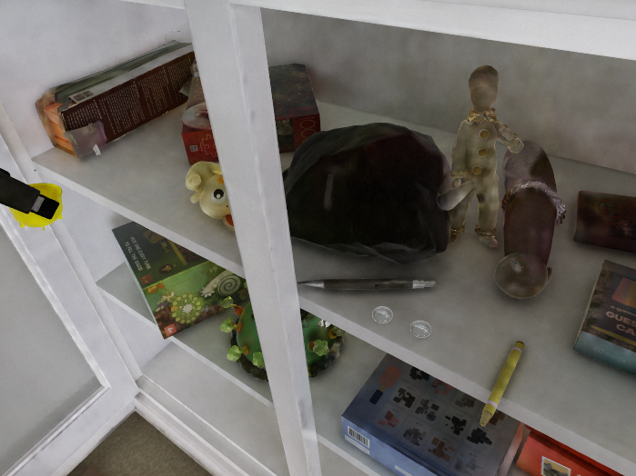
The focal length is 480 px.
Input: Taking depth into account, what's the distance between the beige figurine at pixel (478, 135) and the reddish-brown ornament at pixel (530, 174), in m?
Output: 0.118 m
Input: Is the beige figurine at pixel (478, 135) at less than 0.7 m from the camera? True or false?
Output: True
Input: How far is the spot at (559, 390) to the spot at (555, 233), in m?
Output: 0.208 m
